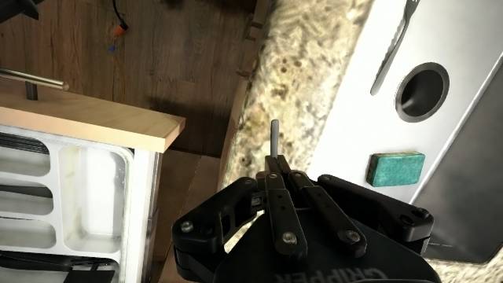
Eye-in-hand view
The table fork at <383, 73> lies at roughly 33 cm from the camera.
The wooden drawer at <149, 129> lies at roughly 23 cm from the camera.
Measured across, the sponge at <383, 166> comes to 7 cm.
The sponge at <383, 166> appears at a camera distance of 38 cm.
